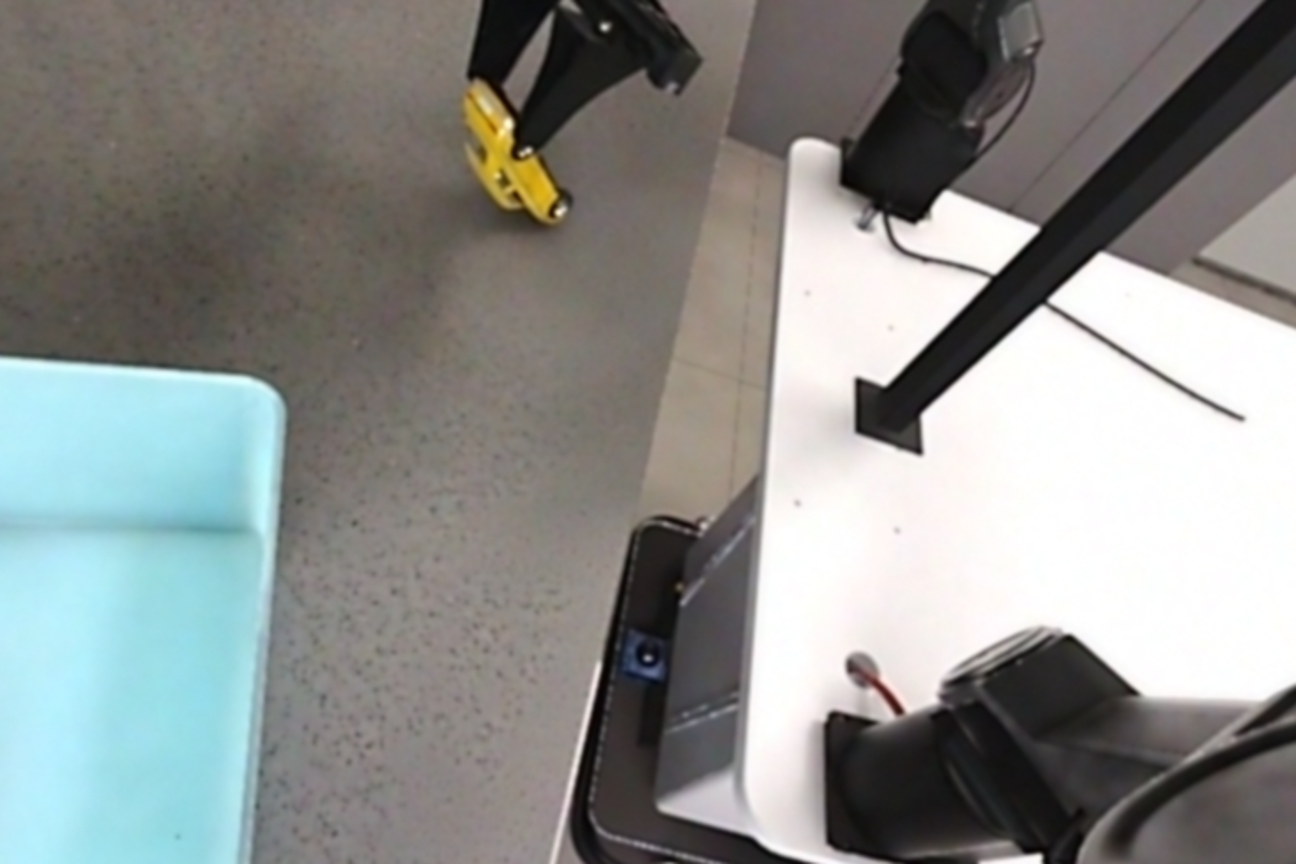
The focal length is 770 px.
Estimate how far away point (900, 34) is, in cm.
182.2
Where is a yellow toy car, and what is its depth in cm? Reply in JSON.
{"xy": [494, 112], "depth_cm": 41.2}
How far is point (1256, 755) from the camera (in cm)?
11.5
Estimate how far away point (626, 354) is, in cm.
46.9
